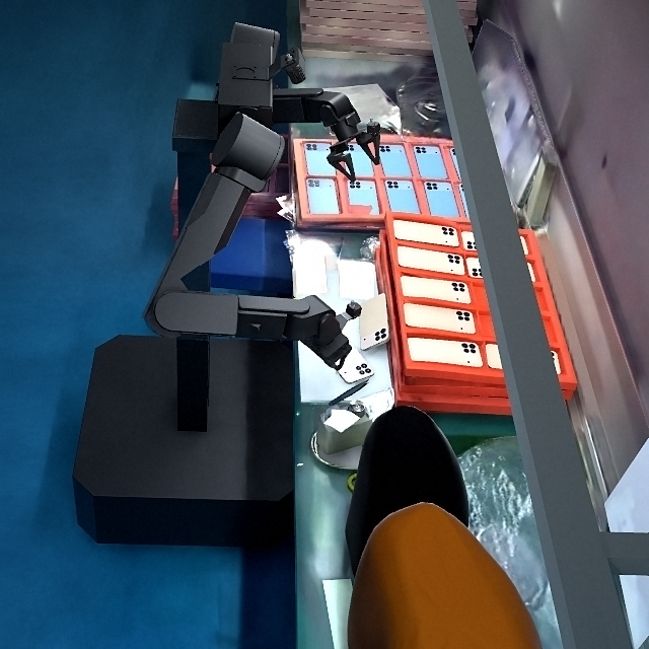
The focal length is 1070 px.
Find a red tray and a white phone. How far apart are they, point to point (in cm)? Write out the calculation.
Red tray: at (349, 215), depth ≈ 284.6 cm
White phone: at (436, 231), depth ≈ 270.3 cm
Difference in the image plane ≈ 22.5 cm
Depth difference = 284.6 - 270.3 = 14.3 cm
Straight-line distance = √(difference in the image plane² + depth difference²) = √(22.5² + 14.3²) = 26.7 cm
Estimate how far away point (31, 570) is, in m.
2.856
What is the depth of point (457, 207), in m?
2.931
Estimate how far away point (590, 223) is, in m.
2.528
